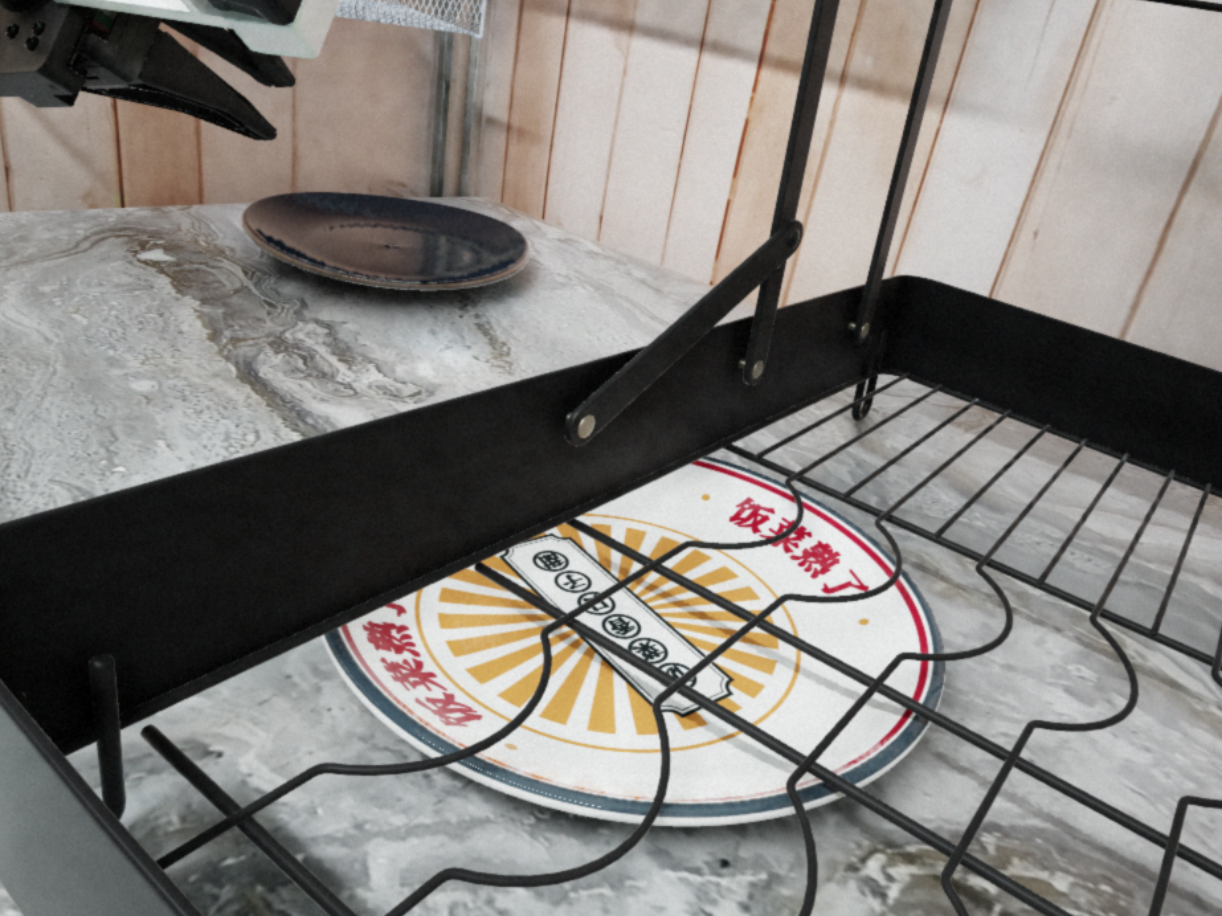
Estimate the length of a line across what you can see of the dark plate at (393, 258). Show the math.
Real size ≈ 16.3 cm
Edges: (241, 223), (528, 259)
Size in pixels = √((528 - 241)² + (259 - 223)²) = 289 px
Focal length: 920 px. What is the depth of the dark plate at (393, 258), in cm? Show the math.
Depth = focal length × real size / size in pixels = 920 × 16.3 / 289 = 51.9 cm
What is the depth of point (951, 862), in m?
0.18
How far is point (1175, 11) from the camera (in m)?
0.47
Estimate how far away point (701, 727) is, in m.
0.23
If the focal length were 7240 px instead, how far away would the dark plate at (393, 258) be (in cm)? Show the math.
Depth = focal length × real size / size in pixels = 7240 × 16.3 / 289 = 408.3 cm
